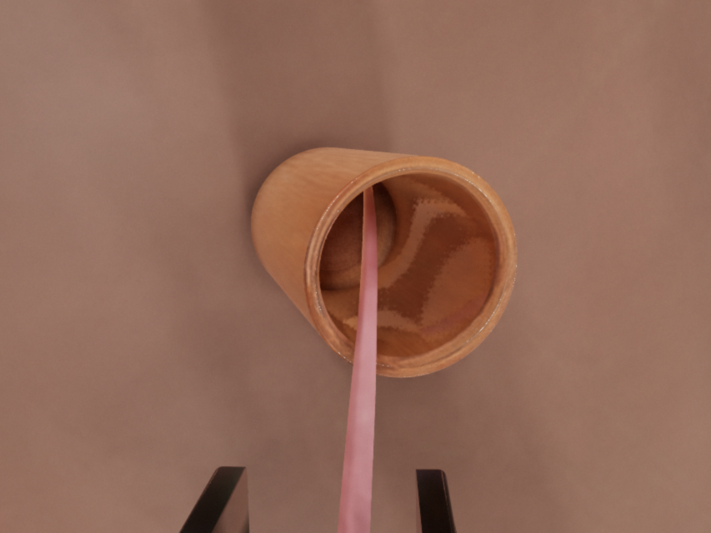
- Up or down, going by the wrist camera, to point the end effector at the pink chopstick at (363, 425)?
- up
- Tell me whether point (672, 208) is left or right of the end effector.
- right
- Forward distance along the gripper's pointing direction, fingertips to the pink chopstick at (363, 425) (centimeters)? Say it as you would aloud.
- three centimetres
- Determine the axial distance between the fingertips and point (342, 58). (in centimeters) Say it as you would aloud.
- eighteen centimetres
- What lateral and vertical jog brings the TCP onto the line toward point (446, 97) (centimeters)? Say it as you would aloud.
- five centimetres right / fourteen centimetres up
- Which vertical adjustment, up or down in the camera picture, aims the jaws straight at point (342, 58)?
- up
